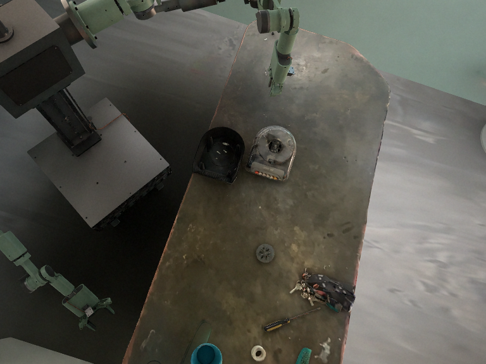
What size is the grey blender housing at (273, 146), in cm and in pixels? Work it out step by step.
Real span ≈ 17.4 cm
Edge pixels: (264, 177), (280, 126)
Apparent span = √((280 − 264)² + (177 − 126)²) = 53 px
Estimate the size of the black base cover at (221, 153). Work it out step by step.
Real span ≈ 15.4 cm
Edge pixels: (198, 146), (241, 160)
Apparent span = √((241 − 198)² + (160 − 146)²) = 45 px
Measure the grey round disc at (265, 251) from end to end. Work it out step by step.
Real span ≈ 5.8 cm
Edge pixels: (265, 243), (265, 262)
Apparent span = 262 − 243 = 19 px
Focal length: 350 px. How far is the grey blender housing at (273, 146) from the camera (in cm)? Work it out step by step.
Distance from the camera = focal length × real span / apparent span = 350 × 17.4 / 53 = 114.9 cm
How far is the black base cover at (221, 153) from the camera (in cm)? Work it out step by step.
Distance from the camera = focal length × real span / apparent span = 350 × 15.4 / 45 = 119.8 cm
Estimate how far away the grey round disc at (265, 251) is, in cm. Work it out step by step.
Distance from the camera = focal length × real span / apparent span = 350 × 5.8 / 19 = 106.8 cm
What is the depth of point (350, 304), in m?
1.082
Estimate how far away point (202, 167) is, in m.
1.158
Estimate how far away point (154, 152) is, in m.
2.013
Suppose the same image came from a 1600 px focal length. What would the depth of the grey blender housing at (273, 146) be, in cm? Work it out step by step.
Distance from the camera = focal length × real span / apparent span = 1600 × 17.4 / 53 = 525.3 cm
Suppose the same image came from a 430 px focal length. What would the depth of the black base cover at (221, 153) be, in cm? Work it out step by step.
Distance from the camera = focal length × real span / apparent span = 430 × 15.4 / 45 = 147.2 cm
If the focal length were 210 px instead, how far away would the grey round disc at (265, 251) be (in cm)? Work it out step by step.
Distance from the camera = focal length × real span / apparent span = 210 × 5.8 / 19 = 64.1 cm
